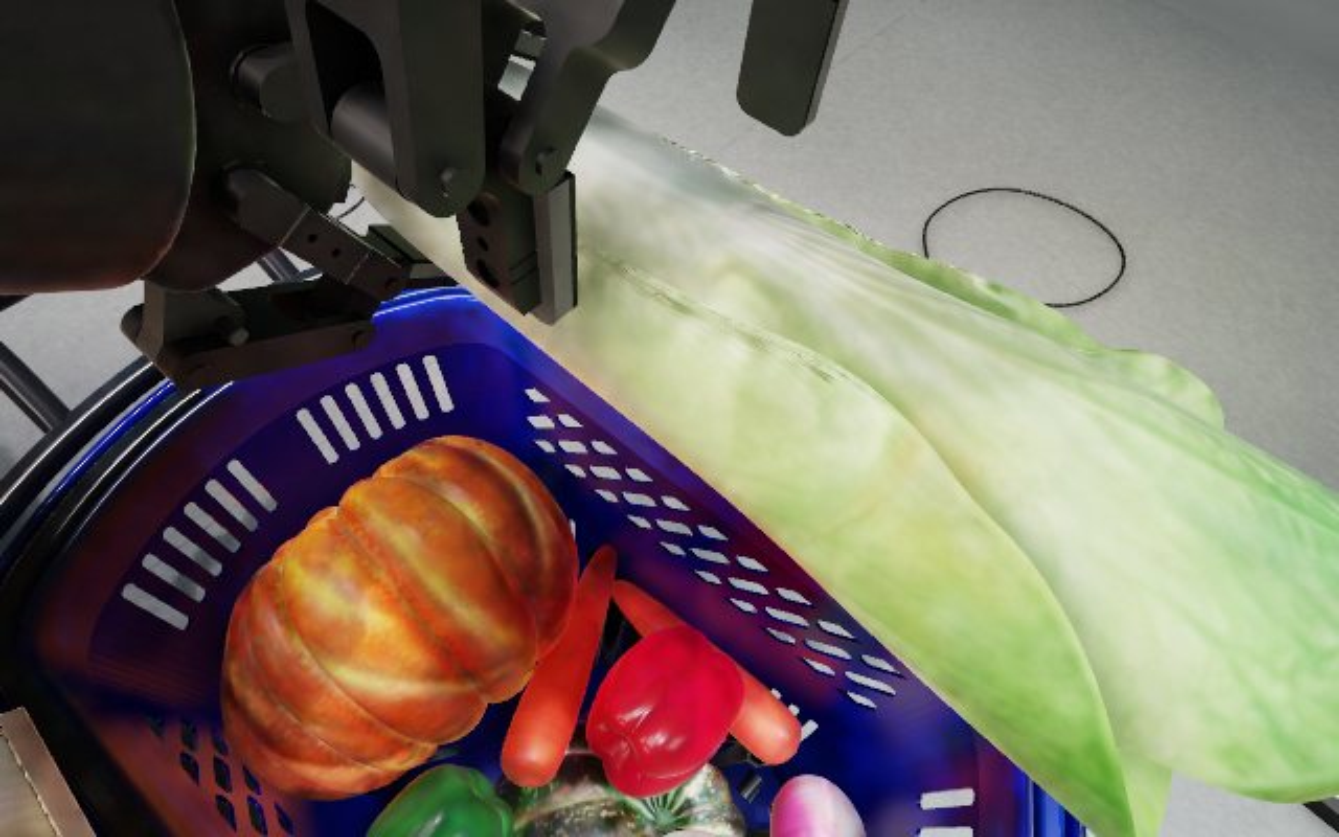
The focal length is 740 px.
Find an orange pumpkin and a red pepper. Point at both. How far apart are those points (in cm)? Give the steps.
Orange pumpkin: at (427, 624), depth: about 37.5 cm
Red pepper: at (678, 720), depth: about 41.3 cm
Difference across the image: about 14.4 cm
Depth difference = 41.3 - 37.5 = 3.8 cm
Total distance = sqrt(difference across the image^2 + depth difference^2) = sqrt(14.4^2 + 3.8^2) = 14.9 cm
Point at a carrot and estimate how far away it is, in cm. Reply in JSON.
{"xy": [538, 741], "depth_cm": 41.5}
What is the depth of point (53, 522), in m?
0.333
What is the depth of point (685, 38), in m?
1.176
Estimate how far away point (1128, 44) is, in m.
1.250
